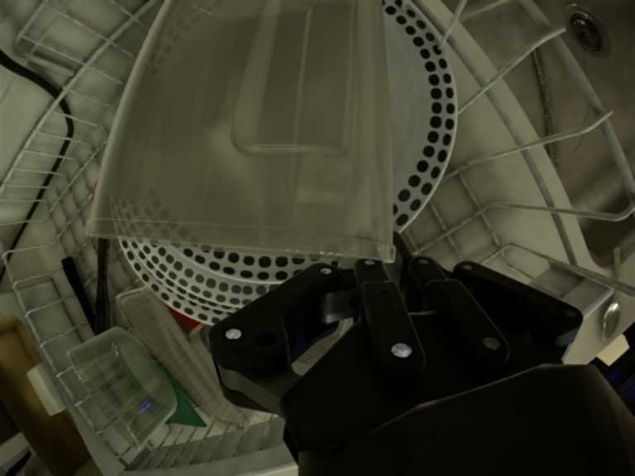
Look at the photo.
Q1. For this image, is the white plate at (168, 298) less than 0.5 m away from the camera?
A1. Yes

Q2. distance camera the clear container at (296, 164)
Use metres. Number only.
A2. 0.109

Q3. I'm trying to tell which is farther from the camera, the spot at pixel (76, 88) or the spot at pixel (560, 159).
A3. spot at pixel (560, 159)

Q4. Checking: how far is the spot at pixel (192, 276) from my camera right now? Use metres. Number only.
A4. 0.245

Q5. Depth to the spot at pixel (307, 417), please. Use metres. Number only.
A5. 0.061

